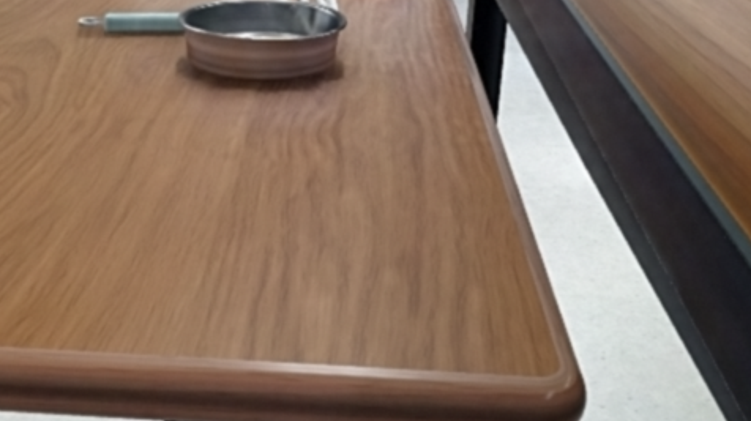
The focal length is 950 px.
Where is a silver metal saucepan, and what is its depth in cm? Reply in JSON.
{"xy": [273, 54], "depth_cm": 51.6}
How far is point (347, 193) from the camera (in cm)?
39.8
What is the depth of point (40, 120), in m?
0.464
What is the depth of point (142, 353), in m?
0.289
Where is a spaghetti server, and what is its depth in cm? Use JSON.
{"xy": [117, 26], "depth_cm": 60.4}
